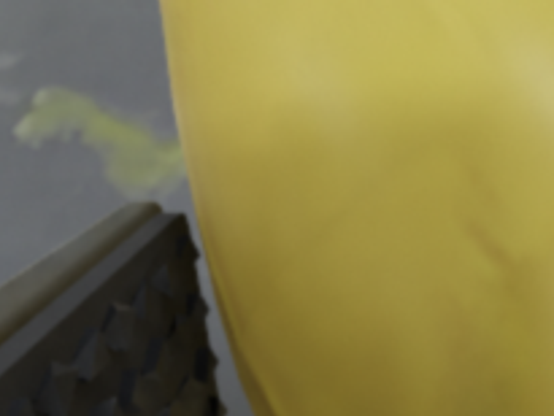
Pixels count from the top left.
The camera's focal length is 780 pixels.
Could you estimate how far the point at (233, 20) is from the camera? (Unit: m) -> 0.057 meters
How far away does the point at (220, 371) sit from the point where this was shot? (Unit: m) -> 0.202 meters
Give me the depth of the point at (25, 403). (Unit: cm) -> 4.8 centimeters
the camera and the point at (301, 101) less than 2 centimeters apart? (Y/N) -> N
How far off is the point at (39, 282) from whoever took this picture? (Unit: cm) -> 5.8 centimeters
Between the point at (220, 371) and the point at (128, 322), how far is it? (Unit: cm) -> 14.6 centimeters
